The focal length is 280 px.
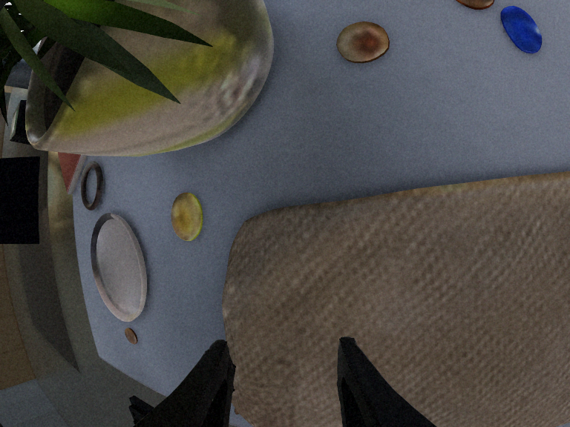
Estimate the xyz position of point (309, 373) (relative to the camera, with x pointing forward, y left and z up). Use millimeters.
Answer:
(171, -17, -112)

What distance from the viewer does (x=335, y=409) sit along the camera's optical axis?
0.536 feet

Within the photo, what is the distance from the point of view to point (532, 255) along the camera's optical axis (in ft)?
0.387

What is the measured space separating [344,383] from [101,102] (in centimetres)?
14.7

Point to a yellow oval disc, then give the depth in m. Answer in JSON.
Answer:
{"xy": [188, 204], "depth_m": 0.244}

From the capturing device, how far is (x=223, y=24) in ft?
0.375

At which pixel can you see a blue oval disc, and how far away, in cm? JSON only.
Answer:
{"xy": [511, 23], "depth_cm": 11.6}

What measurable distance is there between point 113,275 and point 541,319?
1.435 ft

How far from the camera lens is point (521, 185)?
12.0 centimetres

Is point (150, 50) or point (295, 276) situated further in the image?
point (295, 276)

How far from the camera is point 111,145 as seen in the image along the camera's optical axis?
130 mm

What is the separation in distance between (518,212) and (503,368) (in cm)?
10.4

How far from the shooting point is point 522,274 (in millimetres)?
121

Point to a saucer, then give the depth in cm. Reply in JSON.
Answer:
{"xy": [107, 262], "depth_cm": 31.8}

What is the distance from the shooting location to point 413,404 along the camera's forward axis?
146 mm

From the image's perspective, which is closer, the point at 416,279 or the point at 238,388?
the point at 416,279

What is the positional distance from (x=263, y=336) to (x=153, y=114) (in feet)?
0.509

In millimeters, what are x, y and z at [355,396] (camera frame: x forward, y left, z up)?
(64, -20, -51)

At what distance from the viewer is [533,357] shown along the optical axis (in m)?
0.113

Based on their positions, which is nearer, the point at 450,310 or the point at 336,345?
the point at 450,310

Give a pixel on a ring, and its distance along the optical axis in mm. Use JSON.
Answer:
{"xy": [92, 205], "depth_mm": 326}
